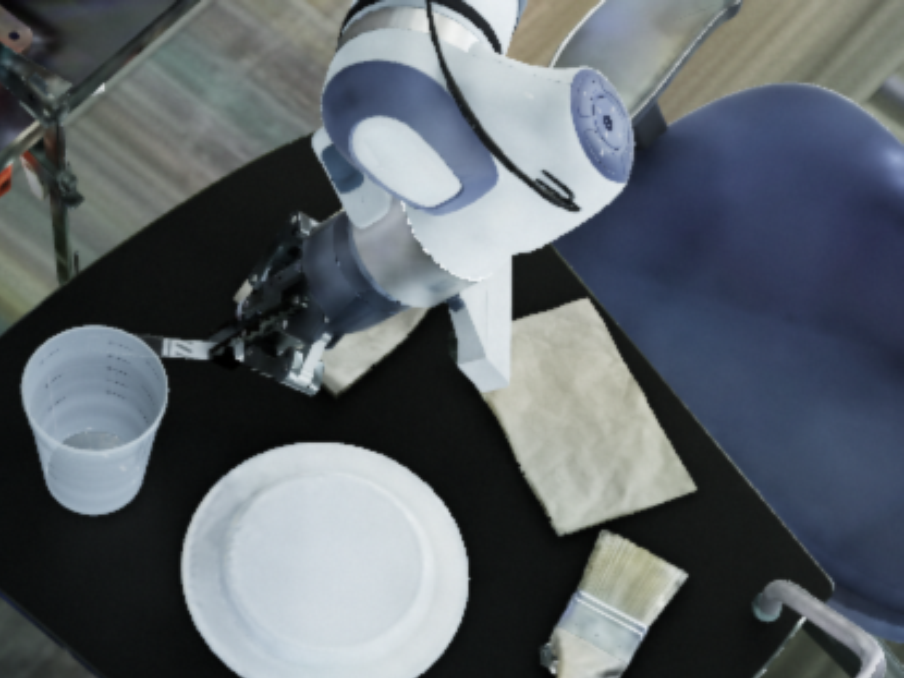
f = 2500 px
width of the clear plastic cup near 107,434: 9 cm
